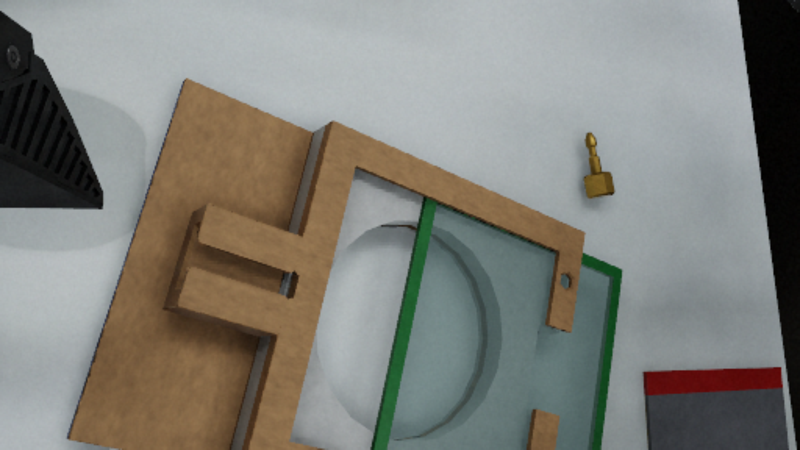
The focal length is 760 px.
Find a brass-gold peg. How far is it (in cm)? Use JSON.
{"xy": [602, 183], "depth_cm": 41.1}
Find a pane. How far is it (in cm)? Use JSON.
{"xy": [450, 369], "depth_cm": 33.3}
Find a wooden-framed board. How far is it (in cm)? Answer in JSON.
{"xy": [239, 228], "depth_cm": 28.8}
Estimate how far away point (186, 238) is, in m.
0.293
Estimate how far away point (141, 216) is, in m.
0.289
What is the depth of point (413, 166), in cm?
33.4
